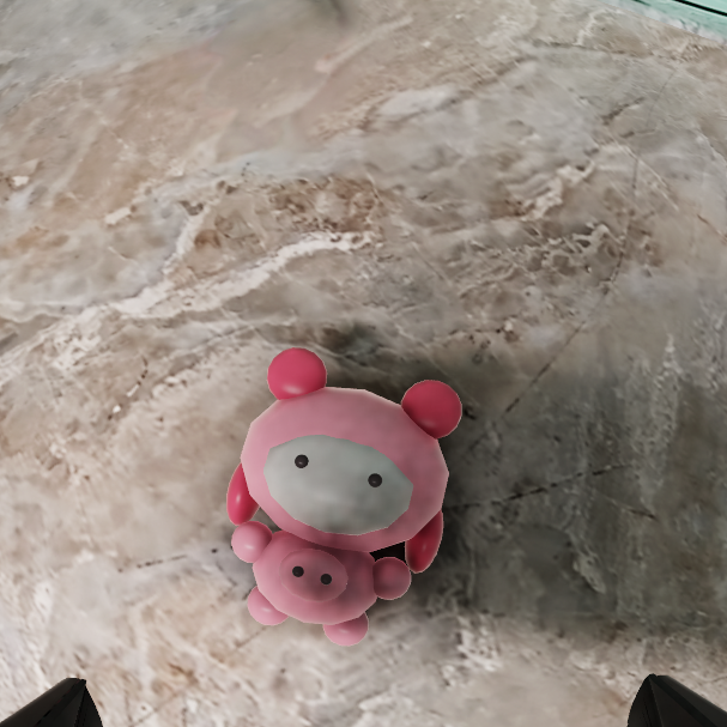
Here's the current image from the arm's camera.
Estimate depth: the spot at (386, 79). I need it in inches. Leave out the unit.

9.6

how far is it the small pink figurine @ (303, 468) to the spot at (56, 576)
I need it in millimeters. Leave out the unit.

99

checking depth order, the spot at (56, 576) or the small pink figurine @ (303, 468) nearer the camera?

small pink figurine @ (303, 468)

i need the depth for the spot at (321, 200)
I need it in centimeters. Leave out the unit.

22.3

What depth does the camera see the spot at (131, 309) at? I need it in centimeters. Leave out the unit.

20.7

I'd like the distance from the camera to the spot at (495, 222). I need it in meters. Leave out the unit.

0.220

